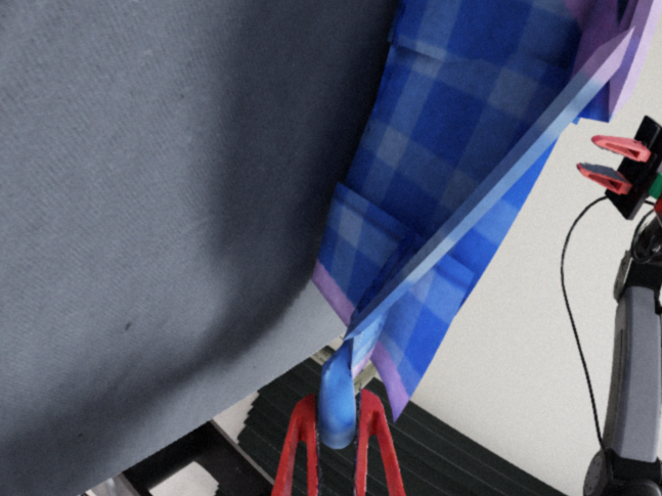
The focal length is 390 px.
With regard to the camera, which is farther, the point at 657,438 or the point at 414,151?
the point at 657,438

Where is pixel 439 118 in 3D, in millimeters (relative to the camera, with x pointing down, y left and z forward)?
(-48, -40, 136)

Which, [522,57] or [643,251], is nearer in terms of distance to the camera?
[522,57]

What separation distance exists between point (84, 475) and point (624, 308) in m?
0.737

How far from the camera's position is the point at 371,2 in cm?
12.3

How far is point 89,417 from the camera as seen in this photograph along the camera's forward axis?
0.106 meters

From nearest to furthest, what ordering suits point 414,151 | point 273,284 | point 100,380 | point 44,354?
point 44,354 < point 100,380 < point 414,151 < point 273,284

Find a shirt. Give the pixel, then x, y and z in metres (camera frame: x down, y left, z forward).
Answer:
[395,262], at (0.004, -0.020, 0.122)

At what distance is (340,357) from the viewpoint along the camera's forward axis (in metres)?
0.121

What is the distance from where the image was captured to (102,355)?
10.2cm

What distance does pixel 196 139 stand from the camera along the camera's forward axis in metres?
0.096

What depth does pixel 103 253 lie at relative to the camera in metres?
0.087

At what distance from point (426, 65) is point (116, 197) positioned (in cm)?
11.9

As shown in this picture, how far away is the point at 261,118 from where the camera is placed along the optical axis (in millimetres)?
112

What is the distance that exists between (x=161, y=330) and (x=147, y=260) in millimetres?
32

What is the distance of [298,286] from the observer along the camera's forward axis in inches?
7.88

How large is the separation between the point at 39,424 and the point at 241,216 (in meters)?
0.095

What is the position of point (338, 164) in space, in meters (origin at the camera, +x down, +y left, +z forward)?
(-0.036, -0.003, 0.168)
